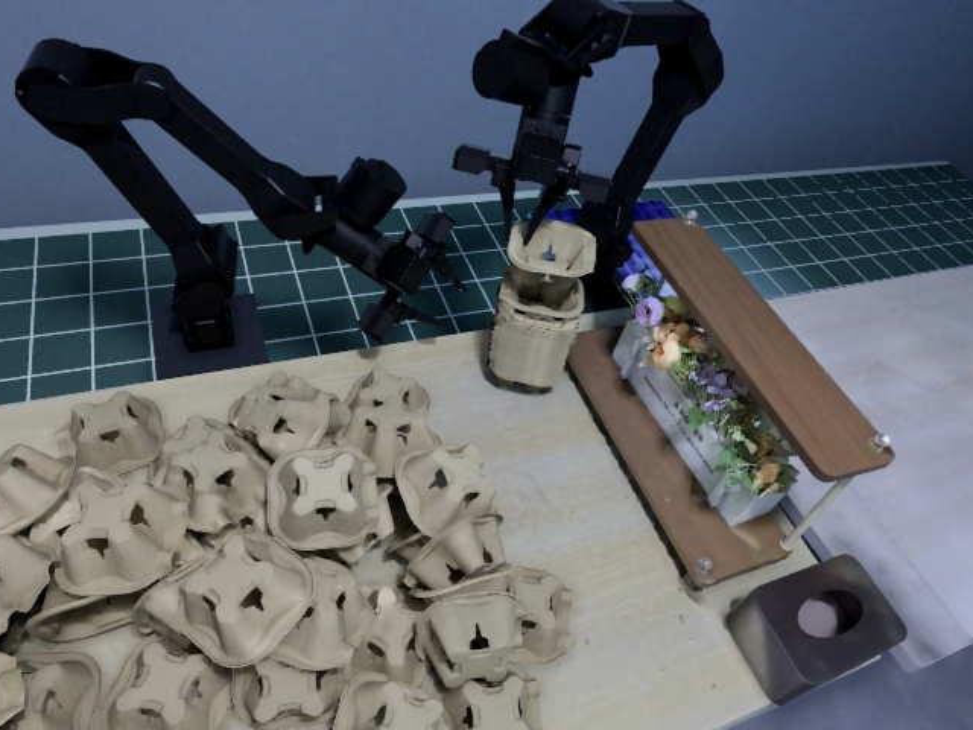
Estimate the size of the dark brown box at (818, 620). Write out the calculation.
True size ≈ 17.3 cm
Edges: (745, 659), (878, 589)
Size in pixels = sqrt((878 - 745)^2 + (659 - 589)^2) = 150 px
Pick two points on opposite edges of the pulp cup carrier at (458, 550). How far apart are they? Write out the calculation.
True size ≈ 10.3 cm
Edges: (406, 566), (500, 538)
Size in pixels = sqrt((500 - 406)^2 + (566 - 538)^2) = 98 px
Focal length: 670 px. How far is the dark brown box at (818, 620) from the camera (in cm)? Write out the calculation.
Distance = focal length * true size / size in pixels = 670 * 17.3 / 150 = 77.3 cm
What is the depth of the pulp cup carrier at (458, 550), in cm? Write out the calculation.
Distance = focal length * true size / size in pixels = 670 * 10.3 / 98 = 70.4 cm
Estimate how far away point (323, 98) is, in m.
1.48
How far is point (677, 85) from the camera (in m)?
0.90
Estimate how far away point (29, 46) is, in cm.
121.2
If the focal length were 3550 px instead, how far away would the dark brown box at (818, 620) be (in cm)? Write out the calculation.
Distance = focal length * true size / size in pixels = 3550 * 17.3 / 150 = 409.4 cm
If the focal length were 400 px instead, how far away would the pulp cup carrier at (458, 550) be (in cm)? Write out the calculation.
Distance = focal length * true size / size in pixels = 400 * 10.3 / 98 = 42.0 cm
